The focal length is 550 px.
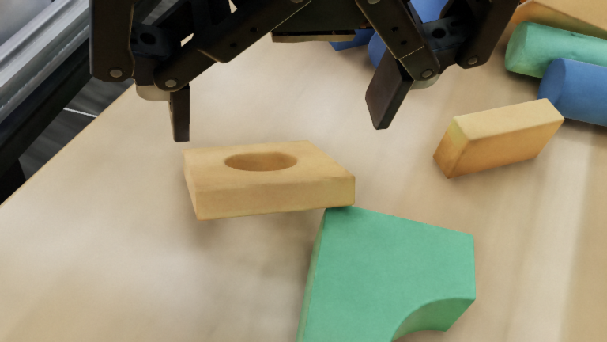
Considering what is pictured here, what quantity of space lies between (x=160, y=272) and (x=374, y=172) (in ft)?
0.46

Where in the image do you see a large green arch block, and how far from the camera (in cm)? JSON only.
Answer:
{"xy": [371, 256], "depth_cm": 25.7}

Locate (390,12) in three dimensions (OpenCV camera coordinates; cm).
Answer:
(2.8, -5.2, 18.2)

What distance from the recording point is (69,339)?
0.25m

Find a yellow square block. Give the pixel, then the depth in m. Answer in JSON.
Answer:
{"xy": [238, 166], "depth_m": 0.302}

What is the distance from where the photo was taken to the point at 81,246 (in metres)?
0.28

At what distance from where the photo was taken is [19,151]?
37.9 centimetres

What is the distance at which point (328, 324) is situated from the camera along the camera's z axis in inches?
9.17

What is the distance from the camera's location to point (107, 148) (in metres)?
0.32

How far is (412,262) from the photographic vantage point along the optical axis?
0.26 meters

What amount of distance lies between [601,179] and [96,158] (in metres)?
0.32

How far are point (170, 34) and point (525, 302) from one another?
22.9cm

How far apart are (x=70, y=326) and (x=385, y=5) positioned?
0.20 metres

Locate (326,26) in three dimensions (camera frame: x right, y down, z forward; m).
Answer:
(0.008, -0.050, 0.192)

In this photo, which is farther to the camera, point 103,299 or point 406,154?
point 406,154

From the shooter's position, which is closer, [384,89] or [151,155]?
[384,89]

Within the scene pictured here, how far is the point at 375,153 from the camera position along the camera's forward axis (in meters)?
0.35

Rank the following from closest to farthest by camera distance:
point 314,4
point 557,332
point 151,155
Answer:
point 314,4
point 557,332
point 151,155

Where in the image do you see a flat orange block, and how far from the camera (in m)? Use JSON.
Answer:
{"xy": [512, 142], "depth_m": 0.341}

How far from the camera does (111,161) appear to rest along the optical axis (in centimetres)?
31.5
